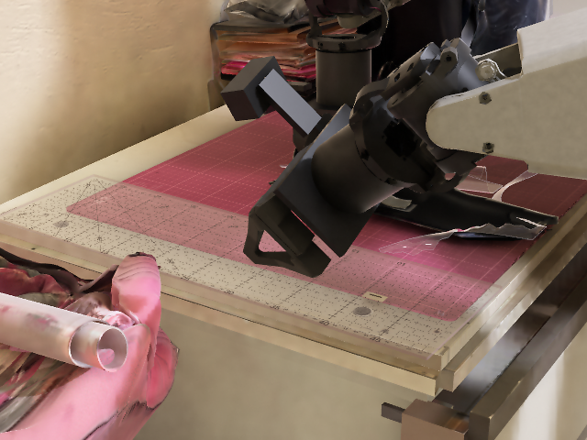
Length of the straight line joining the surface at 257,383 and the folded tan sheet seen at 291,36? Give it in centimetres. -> roughly 56.2 centimeters
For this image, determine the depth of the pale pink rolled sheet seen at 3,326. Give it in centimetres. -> roughly 81.7 centimeters
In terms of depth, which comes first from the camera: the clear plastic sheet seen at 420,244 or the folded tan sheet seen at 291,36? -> the clear plastic sheet
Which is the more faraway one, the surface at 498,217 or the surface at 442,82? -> the surface at 498,217
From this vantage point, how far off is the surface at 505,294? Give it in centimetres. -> roughly 98.2 centimeters
